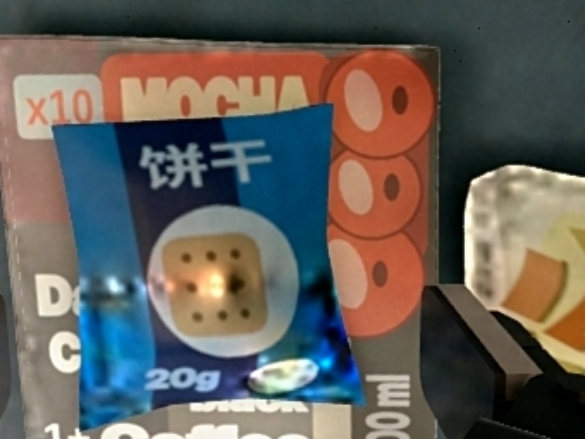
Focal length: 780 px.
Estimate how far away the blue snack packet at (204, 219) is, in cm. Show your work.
Physical span ≈ 7.4 cm
Edge pixels: (195, 119), (221, 400)
Span in the image = √((221 − 195)² + (400 − 119)²) = 282 px
Distance from the camera = focal length × physical span ÷ span in the image = 780 × 7.4 ÷ 282 = 20.5 cm
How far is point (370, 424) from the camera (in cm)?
20.8
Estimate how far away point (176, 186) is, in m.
0.191
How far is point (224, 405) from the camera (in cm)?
20.8
